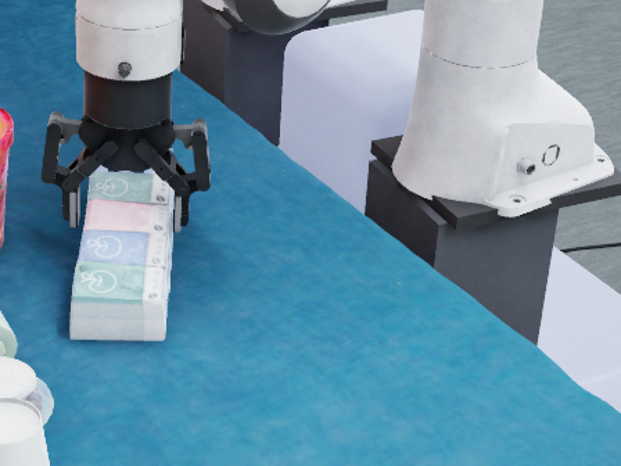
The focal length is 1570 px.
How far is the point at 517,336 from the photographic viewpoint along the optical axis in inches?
53.38

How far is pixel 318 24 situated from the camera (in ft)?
6.407

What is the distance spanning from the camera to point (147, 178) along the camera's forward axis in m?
1.468

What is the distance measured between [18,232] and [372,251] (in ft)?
1.081

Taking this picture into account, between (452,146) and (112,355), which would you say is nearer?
(112,355)

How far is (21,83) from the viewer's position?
1.730 metres

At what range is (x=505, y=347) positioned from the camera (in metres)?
1.340

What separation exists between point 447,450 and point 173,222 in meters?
0.338

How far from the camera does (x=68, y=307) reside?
1.353 metres

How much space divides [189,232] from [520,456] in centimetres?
41.6

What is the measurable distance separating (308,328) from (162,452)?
0.211 meters

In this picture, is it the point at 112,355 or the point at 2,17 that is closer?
the point at 112,355

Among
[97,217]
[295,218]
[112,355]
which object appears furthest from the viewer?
[295,218]

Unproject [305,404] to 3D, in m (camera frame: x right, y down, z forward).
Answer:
(-0.004, 0.136, 1.254)

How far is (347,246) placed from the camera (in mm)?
1469

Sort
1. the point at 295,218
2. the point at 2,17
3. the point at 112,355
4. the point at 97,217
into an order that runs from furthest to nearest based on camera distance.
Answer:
the point at 2,17
the point at 295,218
the point at 97,217
the point at 112,355

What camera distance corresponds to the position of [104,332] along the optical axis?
1.308 metres

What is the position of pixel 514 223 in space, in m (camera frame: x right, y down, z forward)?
(0.201, -0.009, 1.563)

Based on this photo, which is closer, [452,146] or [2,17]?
[452,146]

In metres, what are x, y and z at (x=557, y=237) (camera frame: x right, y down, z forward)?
(0.469, 0.009, 3.014)

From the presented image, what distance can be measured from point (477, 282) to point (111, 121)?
448 mm

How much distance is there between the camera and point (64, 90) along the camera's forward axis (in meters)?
1.721

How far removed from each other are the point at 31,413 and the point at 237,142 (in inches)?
23.78
